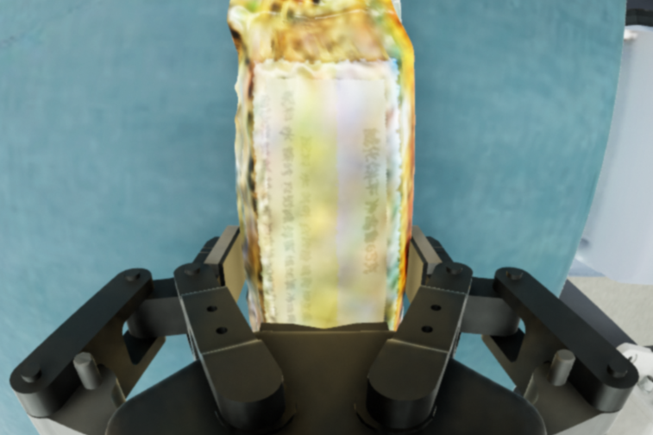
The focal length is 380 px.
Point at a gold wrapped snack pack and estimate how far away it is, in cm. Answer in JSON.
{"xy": [313, 97], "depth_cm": 11.1}
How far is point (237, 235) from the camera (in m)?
0.137
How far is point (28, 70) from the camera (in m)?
0.175
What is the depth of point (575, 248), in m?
0.216
